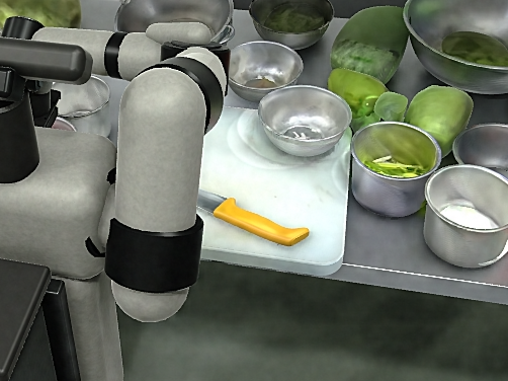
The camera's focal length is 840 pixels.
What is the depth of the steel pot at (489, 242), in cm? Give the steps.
Physical size: about 15.7 cm
Edges: (472, 267), (475, 165)
Apparent size = sqrt((475 - 472)^2 + (267 - 165)^2) = 102 px
Distance = focal length * physical size / apparent size = 840 * 15.7 / 102 = 129.3 cm
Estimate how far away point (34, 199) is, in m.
0.820
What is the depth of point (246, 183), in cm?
139.2
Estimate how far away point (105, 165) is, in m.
0.851
